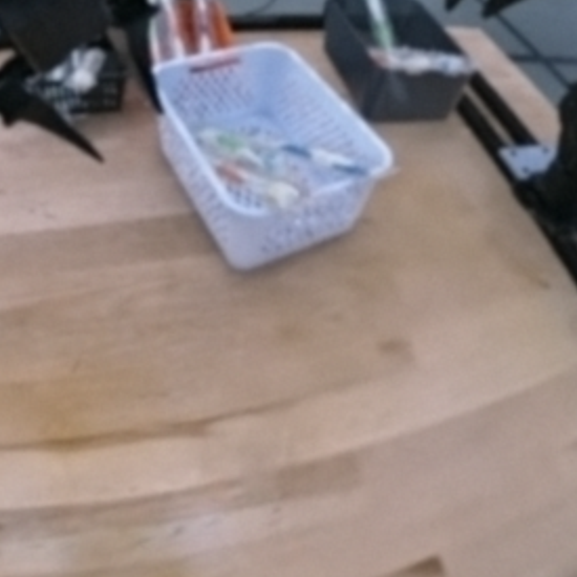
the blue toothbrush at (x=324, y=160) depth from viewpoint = 41.5cm
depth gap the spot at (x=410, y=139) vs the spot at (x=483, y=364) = 14.8cm
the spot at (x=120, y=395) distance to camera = 36.9cm
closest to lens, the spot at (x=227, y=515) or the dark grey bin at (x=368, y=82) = the spot at (x=227, y=515)
